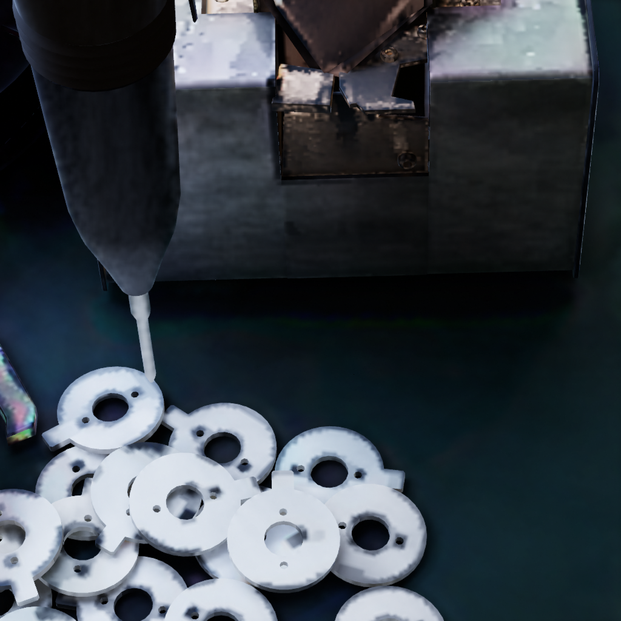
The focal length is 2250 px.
Please determine whether the surface at (67, 73) is closer to the camera than the surface at (518, 318). yes
Is the washer at (264, 561) less than 0.34m out from the lens? no
Tell me the distance from the viewpoint to the surface at (492, 605). (Unit: metres) Reply in plain English. From where the picture was taken, the surface at (492, 605) is about 0.540m away.
If I'm looking through this camera, how far away is the surface at (293, 19) in metres? Reply in plain English. Relative to the camera, the surface at (293, 19) sits at a depth of 0.536m.
Distance, the washer at (264, 561) to the surface at (581, 450) in metres? Reply in plain English. The straight-line distance between the washer at (264, 561) and the surface at (581, 450) is 0.087m.
Tell me the distance between the camera and the surface at (580, 120). (Unit: metres) Reply in plain English. Looking through the camera, the surface at (580, 120) is about 0.547m away.
what is distance of the surface at (320, 524) to the camera
(Unit: metres) Reply in plain English. In camera coordinates, the surface at (320, 524) has a depth of 0.547m.
Depth estimate for the surface at (581, 450), please. (Unit: metres) Reply in plain English. In camera coordinates, the surface at (581, 450) has a depth of 0.566m.
